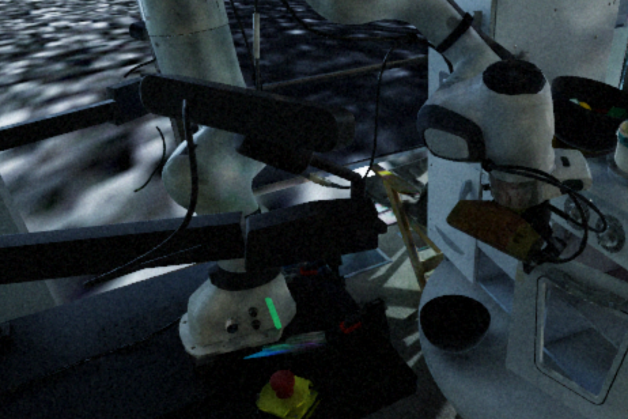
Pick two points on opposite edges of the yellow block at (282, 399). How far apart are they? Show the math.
True size: about 9.8 cm
Edge pixels: (262, 389), (315, 415)
Size in pixels = sqrt((315 - 262)^2 + (415 - 389)^2) = 59 px
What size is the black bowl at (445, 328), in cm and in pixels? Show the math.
True size: about 15.9 cm
Edge pixels: (420, 324), (490, 324)
Size in pixels = 490 - 420 = 70 px
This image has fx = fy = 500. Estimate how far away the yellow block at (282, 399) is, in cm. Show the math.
Depth = focal length * true size / size in pixels = 500 * 9.8 / 59 = 83.1 cm
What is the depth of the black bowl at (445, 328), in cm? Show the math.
Depth = focal length * true size / size in pixels = 500 * 15.9 / 70 = 113.6 cm
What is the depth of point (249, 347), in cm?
91.7
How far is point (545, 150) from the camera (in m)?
0.618
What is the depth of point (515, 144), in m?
0.597
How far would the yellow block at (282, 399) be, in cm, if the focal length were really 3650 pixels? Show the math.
Depth = focal length * true size / size in pixels = 3650 * 9.8 / 59 = 606.3 cm
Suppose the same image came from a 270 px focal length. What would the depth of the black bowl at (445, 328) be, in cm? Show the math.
Depth = focal length * true size / size in pixels = 270 * 15.9 / 70 = 61.3 cm
